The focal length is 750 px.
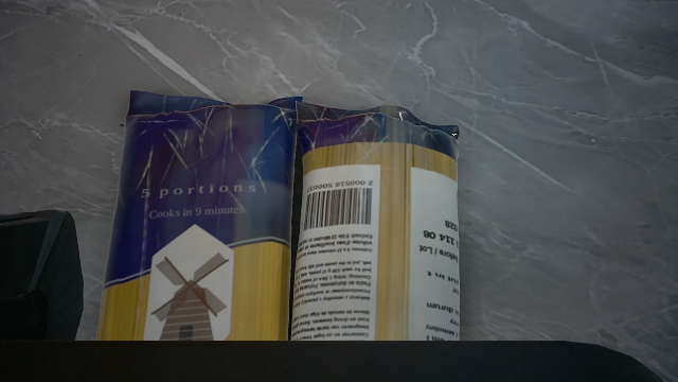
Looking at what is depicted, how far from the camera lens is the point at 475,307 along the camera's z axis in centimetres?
31.6

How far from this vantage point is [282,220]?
312 mm

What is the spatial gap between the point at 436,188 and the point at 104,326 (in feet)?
0.471

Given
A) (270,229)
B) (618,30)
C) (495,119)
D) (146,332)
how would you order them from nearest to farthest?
(146,332) → (270,229) → (495,119) → (618,30)

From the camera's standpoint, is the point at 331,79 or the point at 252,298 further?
the point at 331,79

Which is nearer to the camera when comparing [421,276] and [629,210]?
[421,276]

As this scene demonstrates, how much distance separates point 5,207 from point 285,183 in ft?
0.442

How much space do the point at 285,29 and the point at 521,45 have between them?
12.3 cm

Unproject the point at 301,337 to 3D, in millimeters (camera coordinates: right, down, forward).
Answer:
(-14, 55, 282)

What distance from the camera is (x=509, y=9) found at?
1.312 feet

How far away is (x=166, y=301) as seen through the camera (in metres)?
0.290

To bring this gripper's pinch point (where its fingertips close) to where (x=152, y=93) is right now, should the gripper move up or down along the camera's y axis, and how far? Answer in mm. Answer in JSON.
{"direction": "up", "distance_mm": 54}

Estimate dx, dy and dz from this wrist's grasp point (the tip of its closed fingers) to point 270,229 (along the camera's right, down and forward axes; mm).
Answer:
(-38, 7, 200)

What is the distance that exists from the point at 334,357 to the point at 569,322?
0.304 metres

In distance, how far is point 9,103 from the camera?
1.244 feet

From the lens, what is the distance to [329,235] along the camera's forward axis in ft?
0.976

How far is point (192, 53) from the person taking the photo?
392mm

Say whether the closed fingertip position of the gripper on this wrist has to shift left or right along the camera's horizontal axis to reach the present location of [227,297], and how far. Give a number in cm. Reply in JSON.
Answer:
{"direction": "left", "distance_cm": 5.3}

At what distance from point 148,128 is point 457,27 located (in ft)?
0.555

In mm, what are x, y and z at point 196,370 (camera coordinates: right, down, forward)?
(-5, 6, 26)

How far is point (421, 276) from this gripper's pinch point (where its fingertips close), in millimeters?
184

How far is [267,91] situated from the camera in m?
0.377

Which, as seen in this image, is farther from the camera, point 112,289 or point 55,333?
point 112,289

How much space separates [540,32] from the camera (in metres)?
0.391

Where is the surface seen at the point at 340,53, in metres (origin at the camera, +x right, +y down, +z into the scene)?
(0.001, -0.071, 0.388)

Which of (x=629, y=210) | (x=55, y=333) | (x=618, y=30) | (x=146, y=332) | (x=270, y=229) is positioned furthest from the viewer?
(x=618, y=30)

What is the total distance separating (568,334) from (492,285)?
0.036 meters
